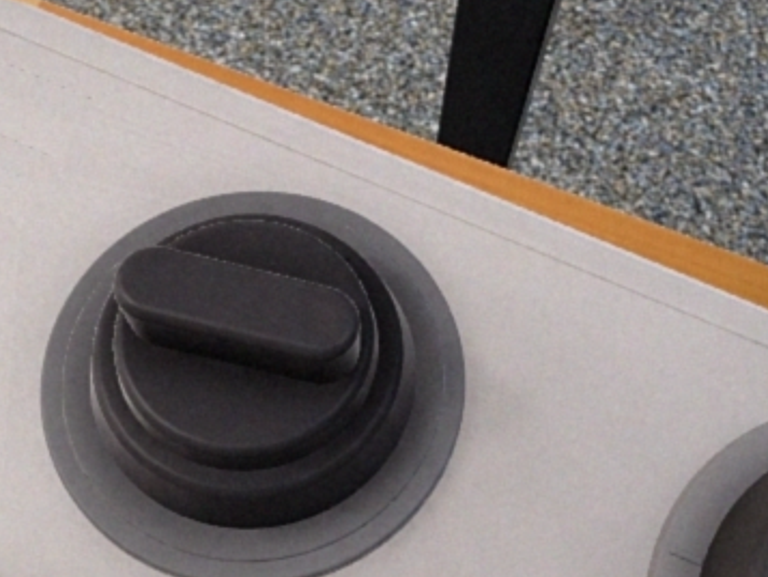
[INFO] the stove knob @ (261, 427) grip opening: 3.6 cm
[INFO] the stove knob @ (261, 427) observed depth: 9.0 cm
